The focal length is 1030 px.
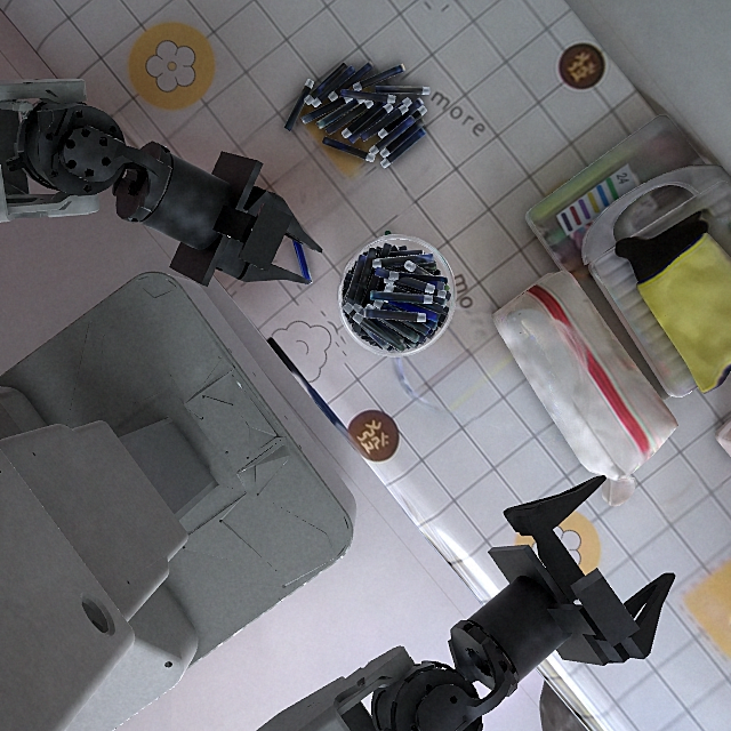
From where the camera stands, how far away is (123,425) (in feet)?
4.862

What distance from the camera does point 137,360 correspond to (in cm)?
147.6

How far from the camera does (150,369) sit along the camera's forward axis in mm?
1476

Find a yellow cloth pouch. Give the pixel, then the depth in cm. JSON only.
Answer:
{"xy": [683, 254], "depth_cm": 90.1}

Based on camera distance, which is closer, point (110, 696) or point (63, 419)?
point (110, 696)

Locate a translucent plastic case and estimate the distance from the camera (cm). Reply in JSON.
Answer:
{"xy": [620, 297], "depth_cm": 92.5}

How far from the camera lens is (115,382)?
1.477 m

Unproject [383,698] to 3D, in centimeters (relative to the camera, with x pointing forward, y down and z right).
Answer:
(73.1, 23.5, 1.3)

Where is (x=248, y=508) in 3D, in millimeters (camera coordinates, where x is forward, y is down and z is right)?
(1480, 205, -168)

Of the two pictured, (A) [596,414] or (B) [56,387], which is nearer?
(A) [596,414]

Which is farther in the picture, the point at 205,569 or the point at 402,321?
the point at 205,569

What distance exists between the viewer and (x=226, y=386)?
1.477 meters

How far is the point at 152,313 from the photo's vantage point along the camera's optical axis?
1473mm

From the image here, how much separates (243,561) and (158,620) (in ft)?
0.511

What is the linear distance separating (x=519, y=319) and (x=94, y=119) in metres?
0.399

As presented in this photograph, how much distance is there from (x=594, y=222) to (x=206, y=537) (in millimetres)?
798

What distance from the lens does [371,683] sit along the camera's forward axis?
0.713 m

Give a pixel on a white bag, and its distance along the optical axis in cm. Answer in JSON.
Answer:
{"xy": [615, 439], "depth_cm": 89.6}

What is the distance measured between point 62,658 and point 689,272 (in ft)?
1.997

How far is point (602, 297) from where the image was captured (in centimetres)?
94.8
